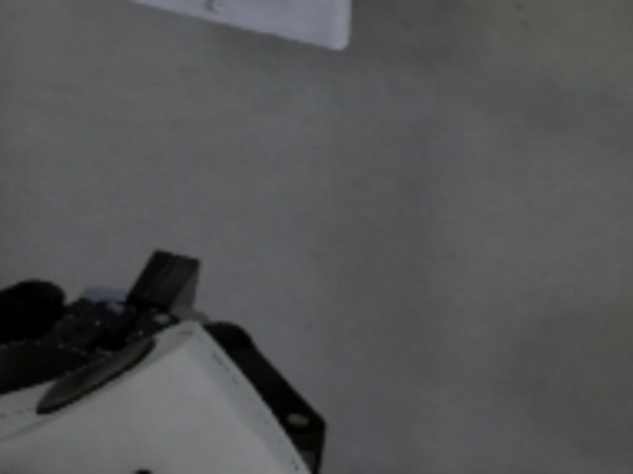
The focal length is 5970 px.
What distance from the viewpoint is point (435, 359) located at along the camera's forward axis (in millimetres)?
1936

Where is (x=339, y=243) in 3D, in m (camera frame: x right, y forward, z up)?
(0.007, 1.875, -0.002)

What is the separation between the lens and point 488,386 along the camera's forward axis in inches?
76.55

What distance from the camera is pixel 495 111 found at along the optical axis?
176.2 cm

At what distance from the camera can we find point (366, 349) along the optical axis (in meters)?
1.944

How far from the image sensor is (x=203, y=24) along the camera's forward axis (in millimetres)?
1761

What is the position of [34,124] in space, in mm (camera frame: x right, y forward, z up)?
(-88, 1855, 35)

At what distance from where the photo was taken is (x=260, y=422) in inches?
55.80

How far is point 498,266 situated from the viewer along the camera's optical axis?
1.859m

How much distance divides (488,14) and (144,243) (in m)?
0.241

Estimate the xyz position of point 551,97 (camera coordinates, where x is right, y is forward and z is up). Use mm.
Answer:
(69, 1744, 41)

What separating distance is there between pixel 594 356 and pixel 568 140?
5.91 inches

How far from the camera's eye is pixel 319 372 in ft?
6.467

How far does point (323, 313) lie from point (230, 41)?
0.182m

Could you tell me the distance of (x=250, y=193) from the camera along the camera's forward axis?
185.9 centimetres

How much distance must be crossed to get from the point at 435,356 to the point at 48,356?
45.4cm
